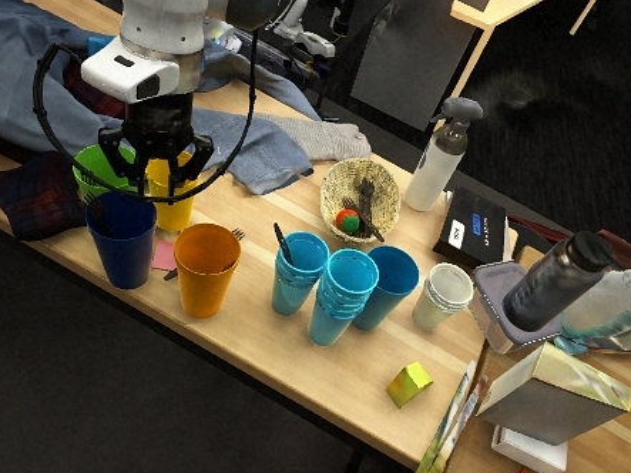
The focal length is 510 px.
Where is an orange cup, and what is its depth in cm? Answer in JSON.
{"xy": [212, 250], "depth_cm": 77.9}
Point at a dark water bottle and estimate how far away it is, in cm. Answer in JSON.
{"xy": [537, 298], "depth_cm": 82.7}
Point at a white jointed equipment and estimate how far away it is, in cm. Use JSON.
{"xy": [291, 26], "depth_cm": 154.5}
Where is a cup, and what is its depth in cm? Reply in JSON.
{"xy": [453, 281], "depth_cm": 89.0}
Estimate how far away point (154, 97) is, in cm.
56.6
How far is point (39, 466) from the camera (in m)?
1.46
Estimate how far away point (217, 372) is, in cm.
176.3
